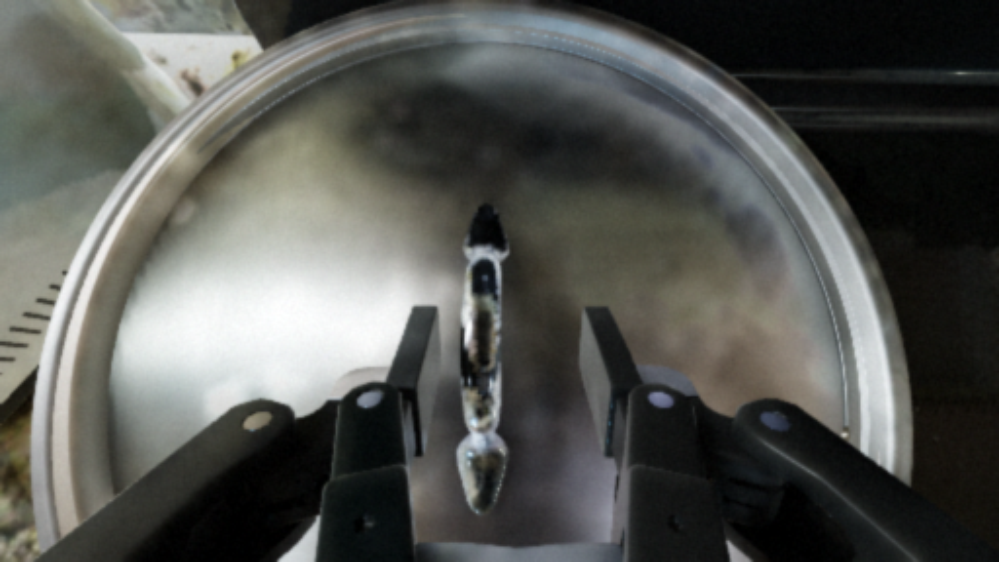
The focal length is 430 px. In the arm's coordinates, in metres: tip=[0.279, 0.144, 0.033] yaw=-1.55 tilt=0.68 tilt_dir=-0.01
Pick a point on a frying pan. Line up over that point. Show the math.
Frying pan: pixel (96, 350)
Where the gripper would land: (507, 340)
Offset right in the image: about -0.156 m
Offset up in the image: about -0.001 m
Image right, in the arm's axes = (cos(yaw), sin(yaw)) = (cos(-1.55), sin(-1.55)) = (0.021, -1.000)
Image up, in the arm's axes = (-sin(yaw), cos(yaw)) = (1.000, 0.021)
Move = offset right * image right + offset up * image up = -0.156 * (0.021, -1.000) + (-0.001) * (1.000, 0.021) = (-0.004, 0.156) m
New position = tip + move = (0.279, 0.144) + (-0.004, 0.156) = (0.275, 0.300) m
Length of the move = sqrt((-0.004)^2 + 0.156^2) = 0.156 m
Lined up already (within 0.02 m)? 0.156 >= 0.02, so no
